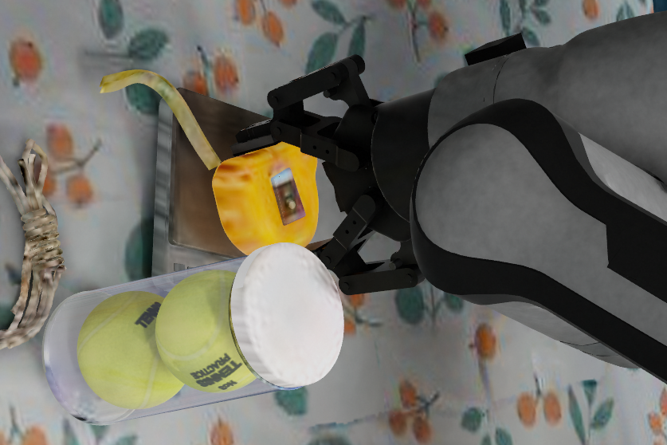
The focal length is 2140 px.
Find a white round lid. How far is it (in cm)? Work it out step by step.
Location: (272, 327)
Edges: (269, 244), (304, 385)
Size in the image = √((304 − 269)² + (385 − 244)²) = 145 px
Actual size ≈ 7.6 cm
Depth = focal length × actual size ÷ size in the image = 2140 × 7.6 ÷ 145 = 112.2 cm
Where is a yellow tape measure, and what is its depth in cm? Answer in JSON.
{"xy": [255, 194], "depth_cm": 126.2}
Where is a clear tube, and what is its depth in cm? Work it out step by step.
Location: (107, 332)
Edges: (150, 277), (180, 409)
Size in the image = √((180 − 150)² + (409 − 277)²) = 135 px
Actual size ≈ 7.4 cm
Depth = focal length × actual size ÷ size in the image = 2140 × 7.4 ÷ 135 = 117.3 cm
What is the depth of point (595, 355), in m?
1.085
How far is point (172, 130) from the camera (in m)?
1.296
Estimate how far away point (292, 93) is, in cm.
124.2
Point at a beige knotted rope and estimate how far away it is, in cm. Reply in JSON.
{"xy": [41, 237], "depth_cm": 120.9}
